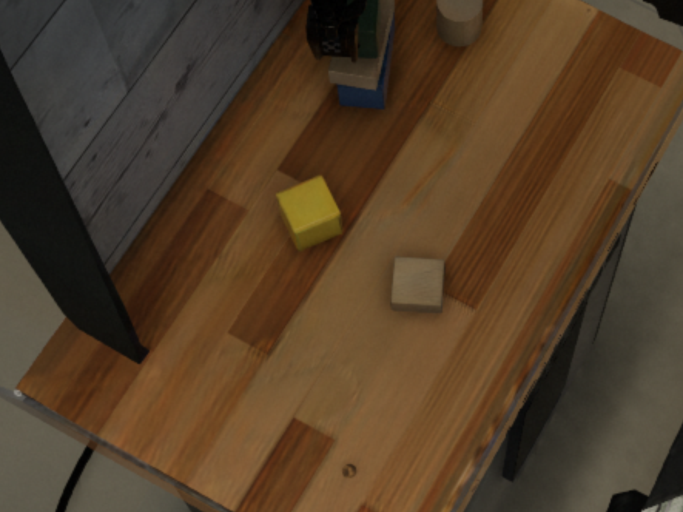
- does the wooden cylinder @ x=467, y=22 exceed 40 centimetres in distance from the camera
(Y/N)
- Y
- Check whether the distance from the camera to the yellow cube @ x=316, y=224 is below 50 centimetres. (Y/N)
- N
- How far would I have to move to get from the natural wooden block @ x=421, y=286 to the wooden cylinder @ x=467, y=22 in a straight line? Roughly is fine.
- 18 centimetres
